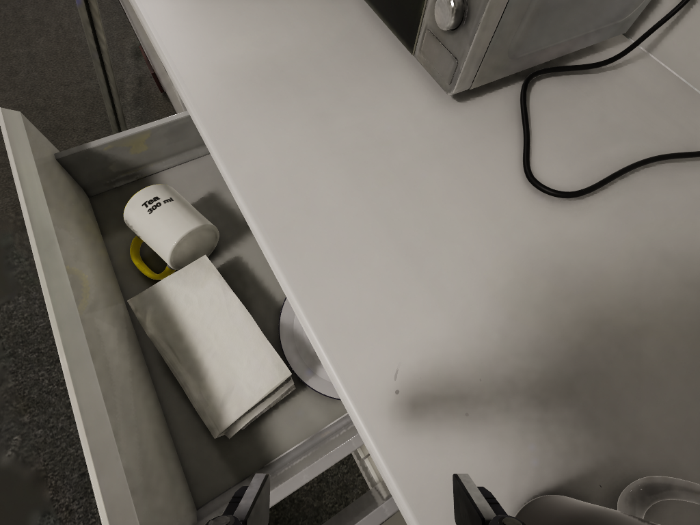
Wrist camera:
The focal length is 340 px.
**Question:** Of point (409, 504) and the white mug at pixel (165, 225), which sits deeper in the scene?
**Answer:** I think the white mug at pixel (165, 225).

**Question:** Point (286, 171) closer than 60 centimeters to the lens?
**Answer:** yes

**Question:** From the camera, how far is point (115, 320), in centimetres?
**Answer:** Approximately 42.3 centimeters.

